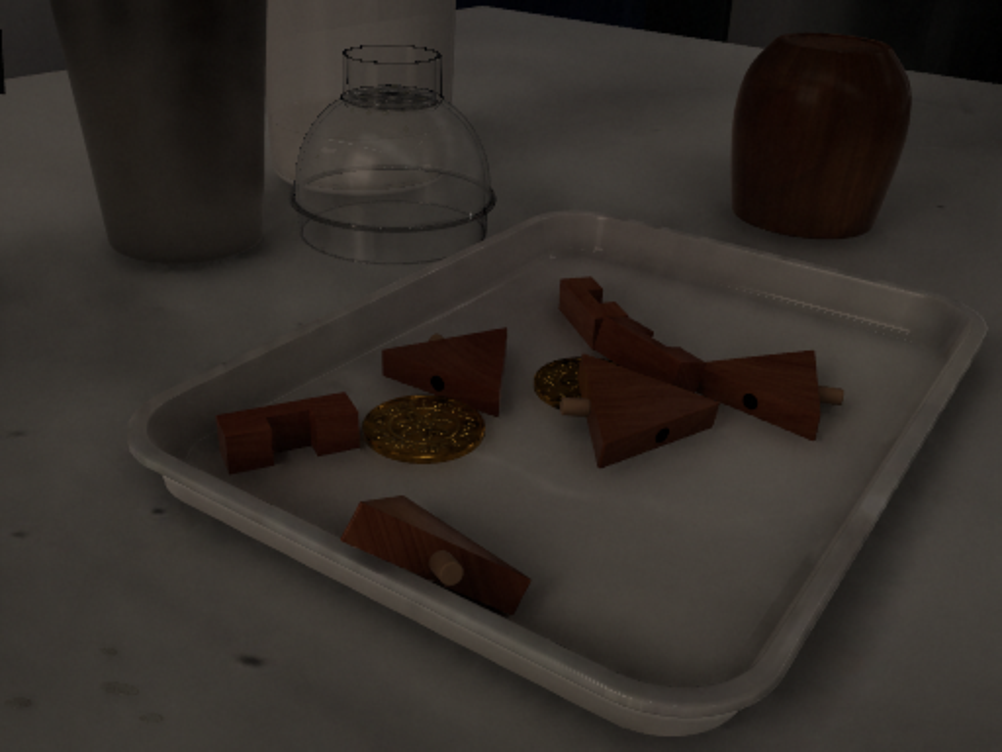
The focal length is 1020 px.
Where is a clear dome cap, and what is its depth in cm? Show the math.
Pixel: (408, 208)
Edges: (299, 154), (484, 154)
Apparent size = 484 − 299 = 185 px
Real size ≈ 7.5 cm
Distance = focal length × real size / apparent size = 1020 × 7.5 / 185 = 41.4 cm
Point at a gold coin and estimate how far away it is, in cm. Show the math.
Pixel: (455, 435)
Edges: (362, 429), (484, 429)
Apparent size = 484 − 362 = 122 px
Real size ≈ 3.4 cm
Distance = focal length × real size / apparent size = 1020 × 3.4 / 122 = 28.4 cm
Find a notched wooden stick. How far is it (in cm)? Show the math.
Pixel: (288, 422)
Edges: (219, 445), (357, 420)
Apparent size = √((357 − 219)² + (445 − 420)²) = 140 px
Real size ≈ 3.7 cm
Distance = focal length × real size / apparent size = 1020 × 3.7 / 140 = 27.0 cm
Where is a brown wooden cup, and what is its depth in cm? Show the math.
Pixel: (791, 183)
Edges: (806, 238), (831, 33)
Apparent size = √((831 − 806)² + (238 − 33)²) = 207 px
Real size ≈ 9.3 cm
Distance = focal length × real size / apparent size = 1020 × 9.3 / 207 = 45.8 cm
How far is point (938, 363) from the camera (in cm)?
34.1
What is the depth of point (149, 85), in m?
0.359
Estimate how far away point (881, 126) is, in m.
0.427
